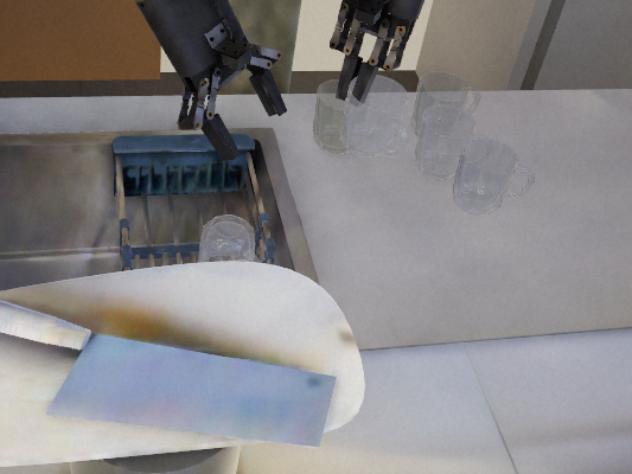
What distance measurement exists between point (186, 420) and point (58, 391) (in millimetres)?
91

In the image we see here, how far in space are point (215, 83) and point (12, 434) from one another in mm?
504

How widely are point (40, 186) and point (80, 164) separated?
0.066 meters

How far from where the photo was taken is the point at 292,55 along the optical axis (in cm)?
155.7

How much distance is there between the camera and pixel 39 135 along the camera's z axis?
4.014ft

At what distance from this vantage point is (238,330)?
2.263 feet

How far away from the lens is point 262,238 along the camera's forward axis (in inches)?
46.60

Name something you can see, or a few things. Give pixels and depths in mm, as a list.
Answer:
- clear mug (370, 127): 1106 mm
- white cutting board (216, 298): 710 mm
- cleaver (259, 403): 641 mm

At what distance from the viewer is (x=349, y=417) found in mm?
648

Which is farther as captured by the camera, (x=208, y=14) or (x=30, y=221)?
(x=30, y=221)

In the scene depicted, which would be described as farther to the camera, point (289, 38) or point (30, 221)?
point (289, 38)

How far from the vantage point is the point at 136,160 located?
1244 millimetres

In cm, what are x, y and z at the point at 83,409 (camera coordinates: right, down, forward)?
(-15.8, 11.8, 61.7)

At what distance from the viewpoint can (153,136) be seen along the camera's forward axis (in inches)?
49.25

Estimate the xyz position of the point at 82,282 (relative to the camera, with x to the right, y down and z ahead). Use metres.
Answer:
(-0.181, 0.035, 0.702)

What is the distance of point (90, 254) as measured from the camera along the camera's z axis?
134.9 centimetres

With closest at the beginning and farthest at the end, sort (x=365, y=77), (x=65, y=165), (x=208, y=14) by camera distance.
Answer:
(x=208, y=14) < (x=365, y=77) < (x=65, y=165)

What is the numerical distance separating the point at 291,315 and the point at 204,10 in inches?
16.37
